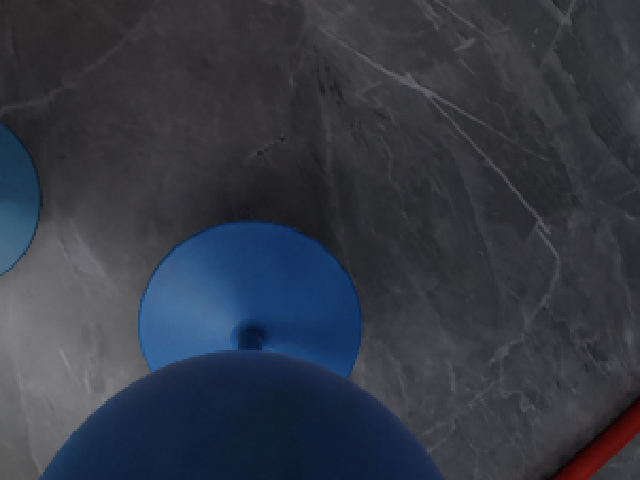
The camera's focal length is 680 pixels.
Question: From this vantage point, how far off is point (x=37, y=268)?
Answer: 259 millimetres

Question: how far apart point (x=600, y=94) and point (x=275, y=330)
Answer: 194 millimetres

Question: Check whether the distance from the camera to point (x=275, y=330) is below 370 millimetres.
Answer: yes

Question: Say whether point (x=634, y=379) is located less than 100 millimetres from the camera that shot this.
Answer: no

